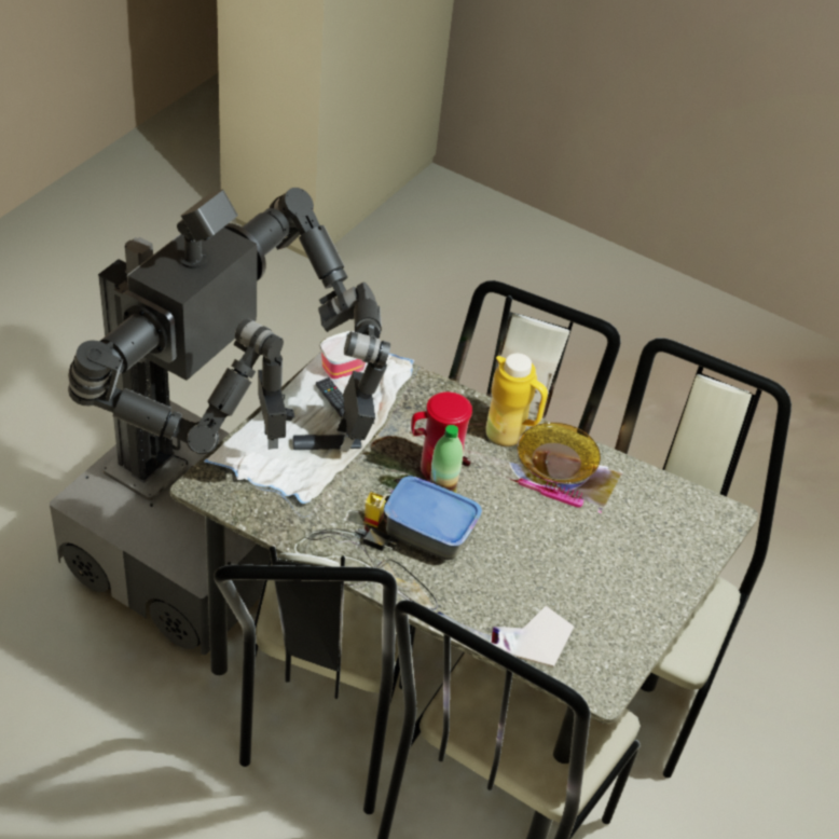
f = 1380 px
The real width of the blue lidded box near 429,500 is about 0.21 m.
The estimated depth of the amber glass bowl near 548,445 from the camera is 3.53 m.
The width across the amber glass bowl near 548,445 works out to 0.21 m.
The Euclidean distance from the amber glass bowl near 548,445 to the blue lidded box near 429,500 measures 0.42 m.
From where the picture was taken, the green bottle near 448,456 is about 3.26 m away.
